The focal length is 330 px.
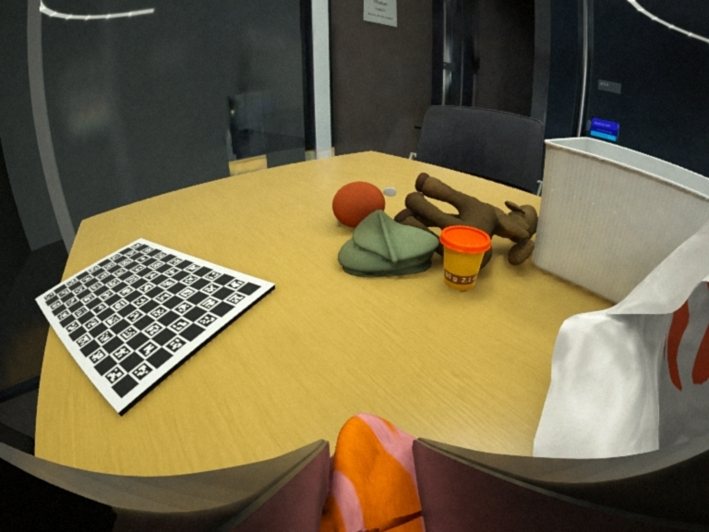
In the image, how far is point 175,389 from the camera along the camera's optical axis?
234 millimetres

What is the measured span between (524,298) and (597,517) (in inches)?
14.40

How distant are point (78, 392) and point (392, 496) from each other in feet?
0.994

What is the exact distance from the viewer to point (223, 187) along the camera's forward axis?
753 millimetres

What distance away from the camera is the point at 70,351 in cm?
24.8

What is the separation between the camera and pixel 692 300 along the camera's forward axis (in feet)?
0.521

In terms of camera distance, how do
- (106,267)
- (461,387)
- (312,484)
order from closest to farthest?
(312,484)
(461,387)
(106,267)

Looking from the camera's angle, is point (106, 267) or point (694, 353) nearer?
point (694, 353)

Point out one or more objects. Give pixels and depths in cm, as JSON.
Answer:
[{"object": "red-orange ball", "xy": [353, 203], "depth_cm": 47.0}, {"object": "yellow play dough can", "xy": [455, 265], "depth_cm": 34.0}]

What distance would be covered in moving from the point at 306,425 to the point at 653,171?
638 millimetres

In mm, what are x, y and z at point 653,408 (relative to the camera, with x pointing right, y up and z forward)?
(181, -87, 131)

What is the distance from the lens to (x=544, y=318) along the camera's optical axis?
1.005 ft

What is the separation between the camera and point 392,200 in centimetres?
62.2

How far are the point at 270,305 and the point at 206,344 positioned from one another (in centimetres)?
8.1

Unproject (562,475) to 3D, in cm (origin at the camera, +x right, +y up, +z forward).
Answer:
(2.2, -2.2, 2.6)

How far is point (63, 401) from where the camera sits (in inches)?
7.91

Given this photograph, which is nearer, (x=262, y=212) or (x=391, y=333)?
(x=391, y=333)

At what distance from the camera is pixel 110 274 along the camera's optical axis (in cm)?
38.2
